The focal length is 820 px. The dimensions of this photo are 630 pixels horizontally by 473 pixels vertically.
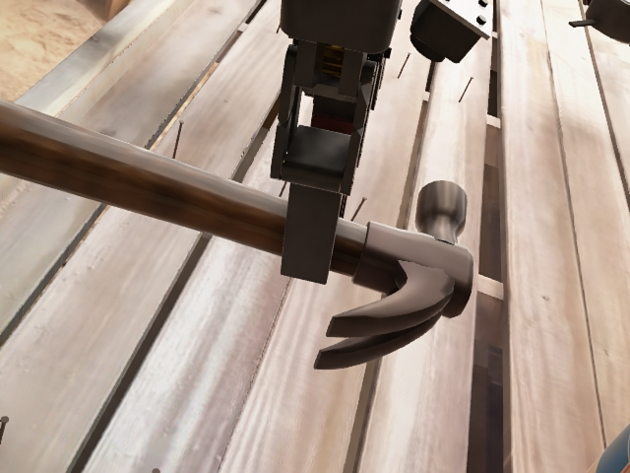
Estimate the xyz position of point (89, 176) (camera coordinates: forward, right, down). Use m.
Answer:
(0.387, -0.107, -0.028)

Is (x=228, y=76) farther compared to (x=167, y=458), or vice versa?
(x=228, y=76)

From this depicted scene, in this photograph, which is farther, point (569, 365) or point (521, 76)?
point (521, 76)

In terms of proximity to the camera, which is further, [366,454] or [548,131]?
[548,131]

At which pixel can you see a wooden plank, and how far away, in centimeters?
(534,316), 66.6 centimeters

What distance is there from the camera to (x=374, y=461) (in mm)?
496

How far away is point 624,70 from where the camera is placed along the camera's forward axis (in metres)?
1.247

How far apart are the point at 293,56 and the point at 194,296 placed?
0.973 feet

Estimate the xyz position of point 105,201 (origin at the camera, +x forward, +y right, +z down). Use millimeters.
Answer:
(394, -101, -17)

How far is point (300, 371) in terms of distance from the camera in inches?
21.14

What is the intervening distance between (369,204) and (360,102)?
0.423 metres

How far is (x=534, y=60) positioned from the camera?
45.99 inches

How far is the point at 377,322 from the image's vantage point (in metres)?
0.355

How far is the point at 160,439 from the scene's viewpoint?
463 mm

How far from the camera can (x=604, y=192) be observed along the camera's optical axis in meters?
0.888

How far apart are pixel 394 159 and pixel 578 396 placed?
11.86 inches

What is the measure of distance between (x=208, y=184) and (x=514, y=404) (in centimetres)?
29.9

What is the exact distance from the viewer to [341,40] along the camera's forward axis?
284 mm
